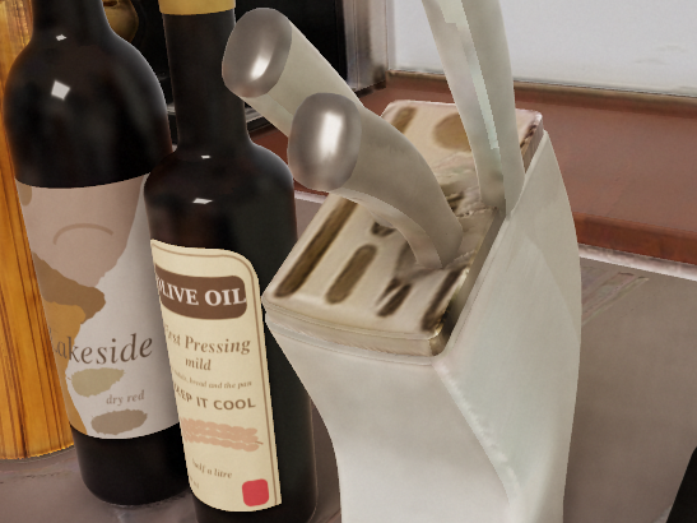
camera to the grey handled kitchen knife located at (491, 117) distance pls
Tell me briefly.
9.8 inches.

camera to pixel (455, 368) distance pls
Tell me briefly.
10.6 inches.

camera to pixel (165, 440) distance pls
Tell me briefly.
17.4 inches.

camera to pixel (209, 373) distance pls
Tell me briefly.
14.8 inches.

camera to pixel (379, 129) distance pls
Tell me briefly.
7.8 inches.

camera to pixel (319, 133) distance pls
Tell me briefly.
7.3 inches.

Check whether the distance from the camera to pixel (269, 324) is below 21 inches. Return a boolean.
true

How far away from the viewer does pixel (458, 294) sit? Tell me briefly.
I'd estimate 10.6 inches.

